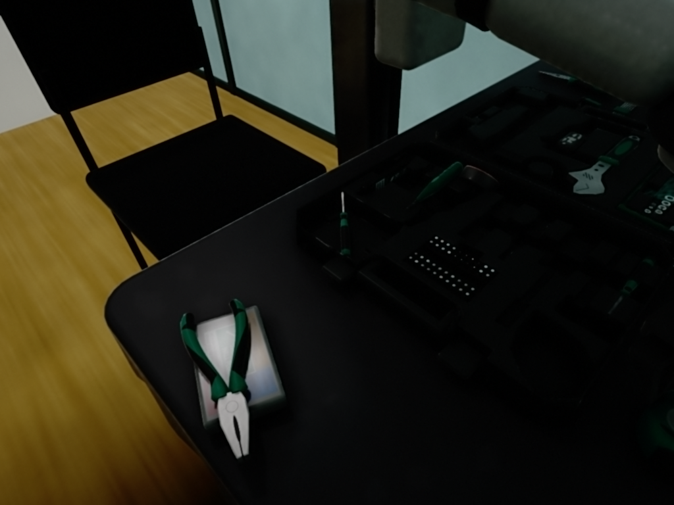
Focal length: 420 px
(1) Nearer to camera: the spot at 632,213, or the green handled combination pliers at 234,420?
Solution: green handled combination pliers at 234,420
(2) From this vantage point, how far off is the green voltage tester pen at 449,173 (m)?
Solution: 0.569
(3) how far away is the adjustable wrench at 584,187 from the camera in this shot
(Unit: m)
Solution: 0.550
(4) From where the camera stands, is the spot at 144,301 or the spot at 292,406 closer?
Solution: spot at 292,406
